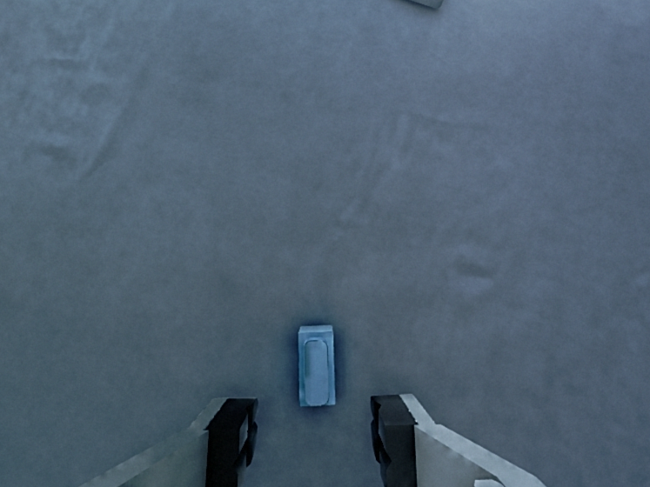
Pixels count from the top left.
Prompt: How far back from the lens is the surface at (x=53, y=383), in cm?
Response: 10.0

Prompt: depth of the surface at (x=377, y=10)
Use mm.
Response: 128

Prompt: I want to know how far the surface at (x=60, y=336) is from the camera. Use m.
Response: 0.103

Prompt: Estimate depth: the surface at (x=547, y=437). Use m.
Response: 0.100

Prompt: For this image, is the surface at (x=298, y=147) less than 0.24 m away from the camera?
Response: yes

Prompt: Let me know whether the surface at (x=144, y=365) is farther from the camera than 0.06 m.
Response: yes

